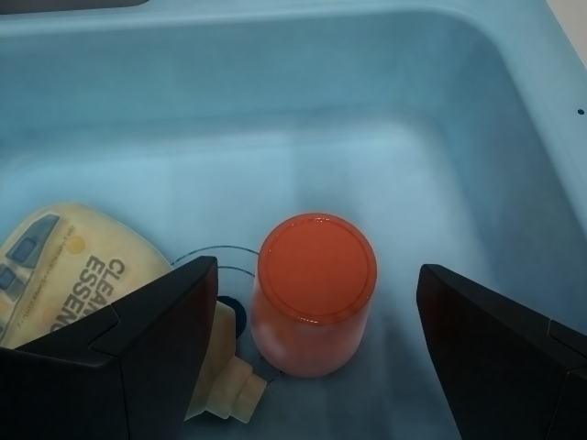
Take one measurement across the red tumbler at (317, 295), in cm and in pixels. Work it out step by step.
Physical size ~ 3.0 cm
Endpoints: (254, 283), (370, 306)
Apparent size = sqrt((370 - 254)**2 + (306 - 283)**2) = 118 px
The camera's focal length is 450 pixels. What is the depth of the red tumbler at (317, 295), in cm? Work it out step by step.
Depth = focal length * physical size / apparent size = 450 * 3.0 / 118 = 11.4 cm
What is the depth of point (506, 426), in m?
0.07
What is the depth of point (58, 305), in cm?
13.4
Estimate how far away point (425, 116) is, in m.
0.19
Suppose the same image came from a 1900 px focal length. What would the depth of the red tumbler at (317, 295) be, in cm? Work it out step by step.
Depth = focal length * physical size / apparent size = 1900 * 3.0 / 118 = 48.3 cm
